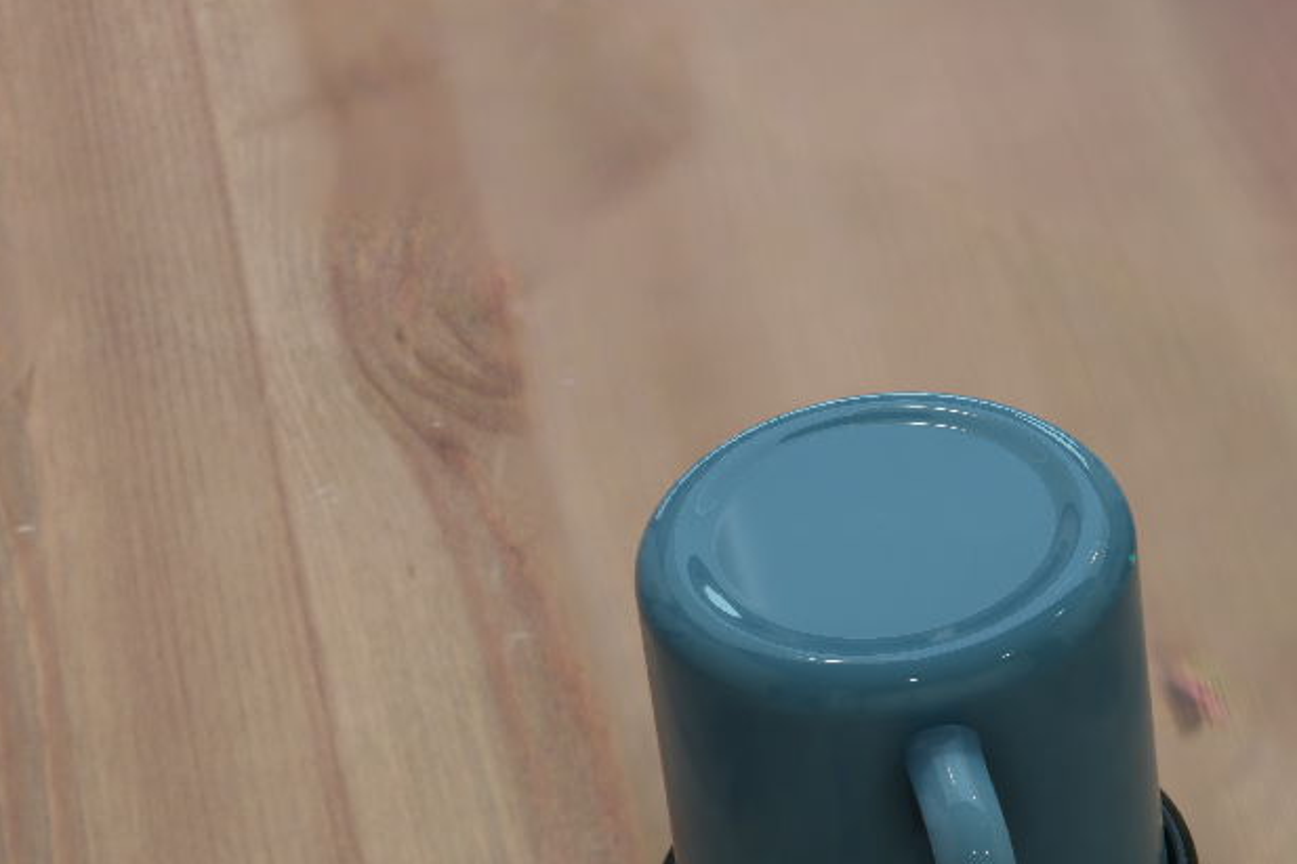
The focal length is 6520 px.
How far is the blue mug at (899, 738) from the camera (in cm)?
105.6
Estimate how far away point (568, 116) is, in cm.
129.9
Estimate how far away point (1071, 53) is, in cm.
129.4
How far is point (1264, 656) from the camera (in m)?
1.13
